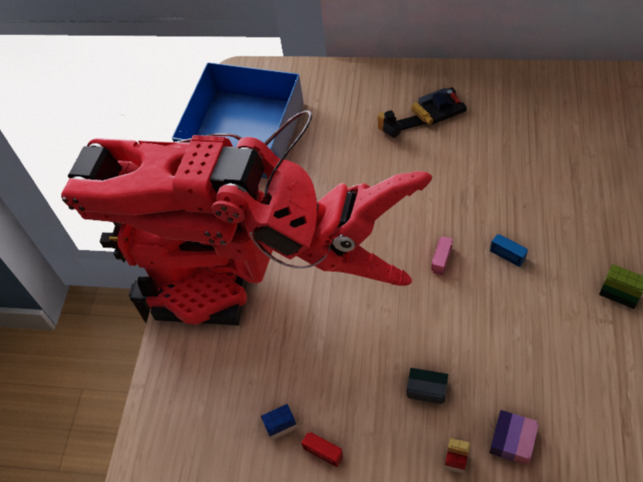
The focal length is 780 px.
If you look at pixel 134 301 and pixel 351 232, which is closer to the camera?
pixel 351 232

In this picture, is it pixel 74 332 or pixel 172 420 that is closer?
pixel 172 420

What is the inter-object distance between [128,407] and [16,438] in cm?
90.9

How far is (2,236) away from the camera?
1.357 m

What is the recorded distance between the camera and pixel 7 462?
4.651 feet

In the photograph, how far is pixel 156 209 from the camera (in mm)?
588

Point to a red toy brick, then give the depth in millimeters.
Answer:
(324, 450), 606 millimeters

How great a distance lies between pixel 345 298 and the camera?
0.698 meters

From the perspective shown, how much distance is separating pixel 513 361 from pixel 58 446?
104.7cm

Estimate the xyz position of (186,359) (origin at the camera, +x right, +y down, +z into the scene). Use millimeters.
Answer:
(-118, 103, 679)

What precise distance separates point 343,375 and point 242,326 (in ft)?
0.337

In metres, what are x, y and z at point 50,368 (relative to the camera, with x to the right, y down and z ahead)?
(-0.531, 0.250, 1.516)

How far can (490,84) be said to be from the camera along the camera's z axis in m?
0.825

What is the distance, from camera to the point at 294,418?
64.0 cm

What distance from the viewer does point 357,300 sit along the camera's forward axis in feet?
2.282

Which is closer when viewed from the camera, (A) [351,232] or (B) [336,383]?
(A) [351,232]

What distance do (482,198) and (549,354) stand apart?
0.557ft

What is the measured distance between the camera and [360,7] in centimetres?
80.9
